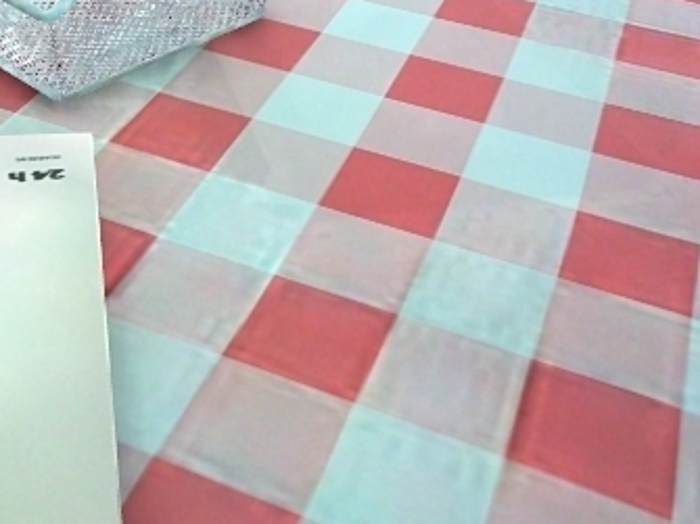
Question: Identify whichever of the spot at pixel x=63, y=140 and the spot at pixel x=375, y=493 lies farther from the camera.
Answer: The spot at pixel x=63, y=140.

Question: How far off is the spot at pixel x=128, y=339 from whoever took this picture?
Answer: ~27.2 cm.

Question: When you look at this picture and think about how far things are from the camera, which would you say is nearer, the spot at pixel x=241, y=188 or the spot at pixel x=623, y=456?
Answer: The spot at pixel x=623, y=456.

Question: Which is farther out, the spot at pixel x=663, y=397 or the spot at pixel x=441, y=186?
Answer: The spot at pixel x=441, y=186.

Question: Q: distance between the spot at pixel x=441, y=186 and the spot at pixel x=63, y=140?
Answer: ~13.7 cm.

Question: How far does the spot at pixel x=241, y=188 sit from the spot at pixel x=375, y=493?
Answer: ~12.9 cm.

